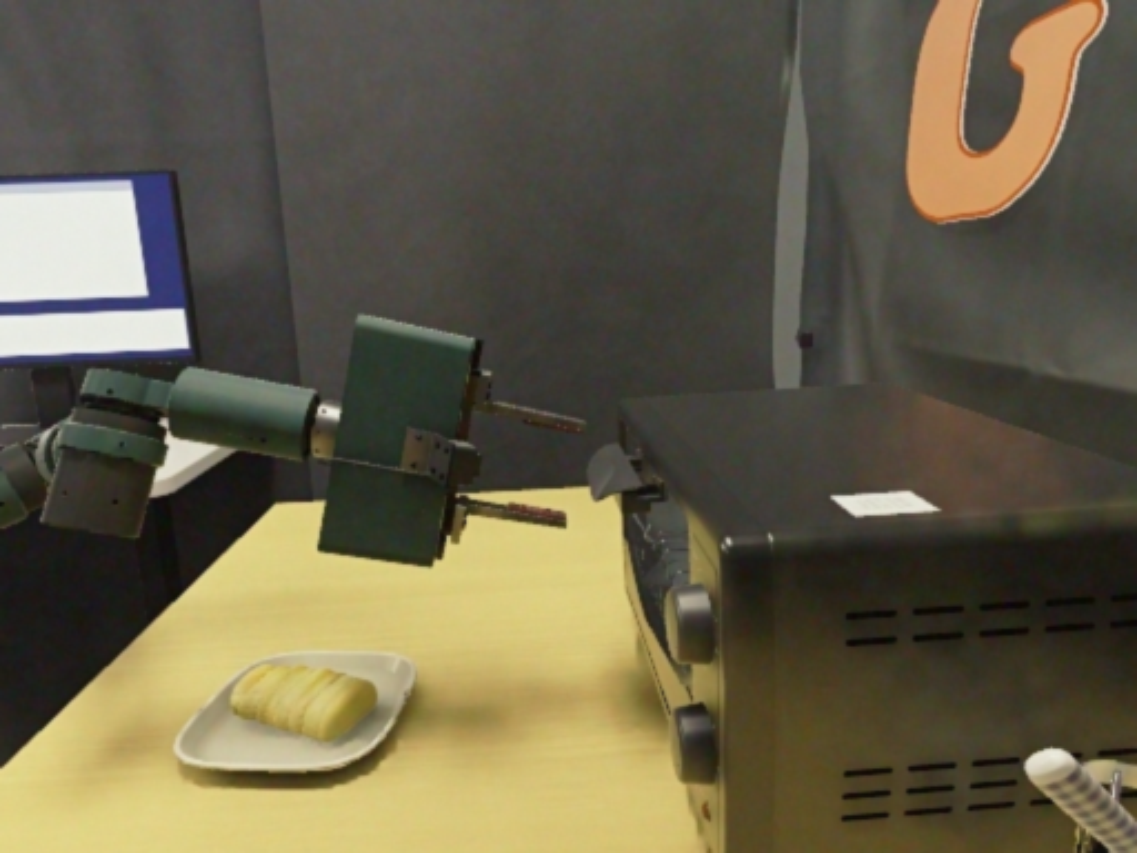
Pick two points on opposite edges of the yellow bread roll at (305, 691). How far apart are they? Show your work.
True size ~ 4.4 cm
Edge pixels: (295, 732), (312, 669)
Size in the image = sqrt((312 - 295)**2 + (732 - 669)**2) = 65 px
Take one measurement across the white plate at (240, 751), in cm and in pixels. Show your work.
True size ~ 14.4 cm
Edge pixels: (198, 710), (399, 710)
Size in the image = 399 - 198 = 201 px
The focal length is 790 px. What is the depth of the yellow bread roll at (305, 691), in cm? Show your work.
Depth = focal length * true size / size in the image = 790 * 4.4 / 65 = 53.5 cm
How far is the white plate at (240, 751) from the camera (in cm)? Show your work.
Depth = focal length * true size / size in the image = 790 * 14.4 / 201 = 56.6 cm
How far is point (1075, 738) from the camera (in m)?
0.361
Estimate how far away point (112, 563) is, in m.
1.609
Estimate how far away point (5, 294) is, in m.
1.327
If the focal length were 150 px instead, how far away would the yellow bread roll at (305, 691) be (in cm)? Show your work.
Depth = focal length * true size / size in the image = 150 * 4.4 / 65 = 10.2 cm
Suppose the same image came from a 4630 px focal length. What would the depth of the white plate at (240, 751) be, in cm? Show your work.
Depth = focal length * true size / size in the image = 4630 * 14.4 / 201 = 331.7 cm
